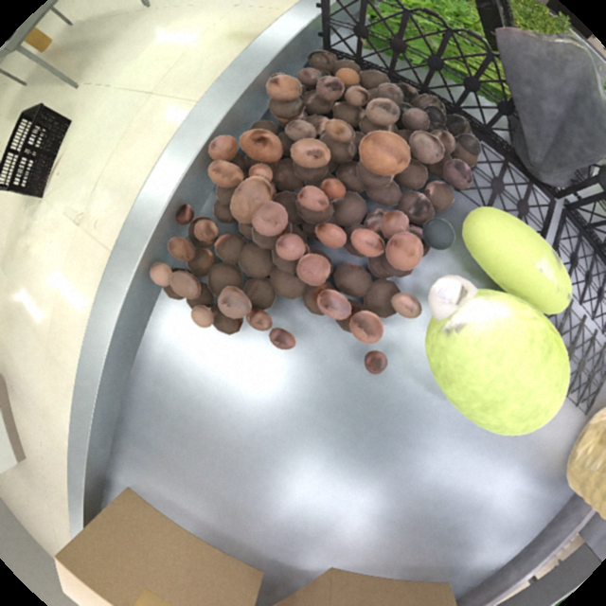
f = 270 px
Q1. how far the potato near 227,302 from the black plastic lattice divider near 489,134
A1. 13.8 inches

Q2. Would you say point 187,493 lies more than 5.1 inches from where the camera is?
A2. yes

Q3. How far away does the large yellow-green oval produce near 471,360 sit from the point where this was shot?
A3. 6.5 inches

Q4. What distance is the potato near 227,302 from the camera at?
A4. 8.9 inches

Q5. Check whether point 309,571 lies at a greater depth than the black plastic lattice divider near 489,134.
A5. yes

Q6. Please verify whether the lens is less than 22 inches from point 311,340.
A6. yes

Q7. Kindly provide the distance between point 217,528 and the large yellow-green oval produce near 471,360.
A7. 16.7 inches

Q8. Tell me the distance from the viewpoint to point 318,419.
A8. 11.0 inches

